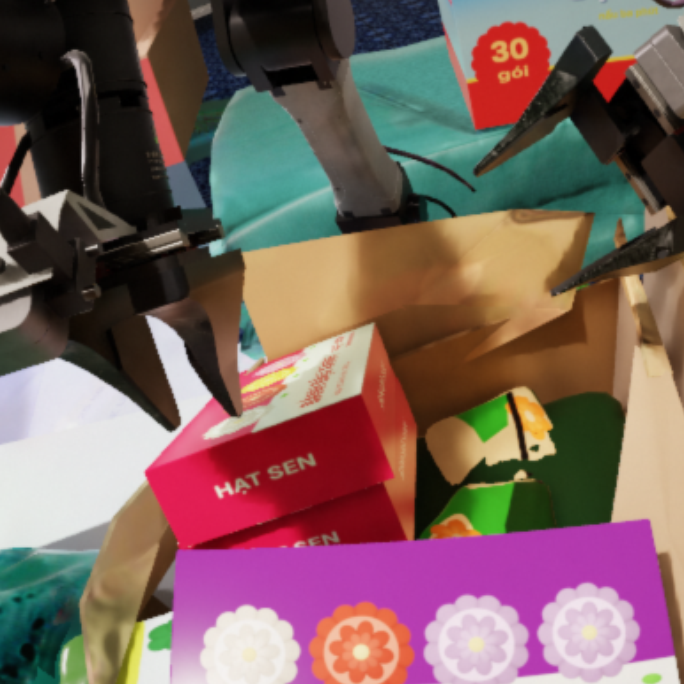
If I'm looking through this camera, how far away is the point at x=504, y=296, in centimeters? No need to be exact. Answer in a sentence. The point at x=504, y=296 sits 56cm from the camera.
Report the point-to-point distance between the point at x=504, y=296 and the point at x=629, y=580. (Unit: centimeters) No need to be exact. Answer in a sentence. Measured in 3D, the distance from the point at x=504, y=296 to the point at x=629, y=580 is 31cm.
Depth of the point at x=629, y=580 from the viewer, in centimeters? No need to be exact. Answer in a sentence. The distance between the camera and the point at x=629, y=580 comes out to 29cm.
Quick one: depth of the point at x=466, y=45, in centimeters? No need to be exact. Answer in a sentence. Along the camera's viewing axis, the point at x=466, y=45 is 91cm out.
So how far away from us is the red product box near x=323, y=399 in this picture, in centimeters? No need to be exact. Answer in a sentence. The distance from the camera to the red product box near x=323, y=399 is 39cm.
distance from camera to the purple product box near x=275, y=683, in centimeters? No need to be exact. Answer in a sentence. From the lens, the purple product box near x=275, y=683 is about 29cm away.
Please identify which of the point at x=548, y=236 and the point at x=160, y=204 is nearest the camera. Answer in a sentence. Of the point at x=548, y=236 and the point at x=160, y=204, the lower depth value goes to the point at x=160, y=204.
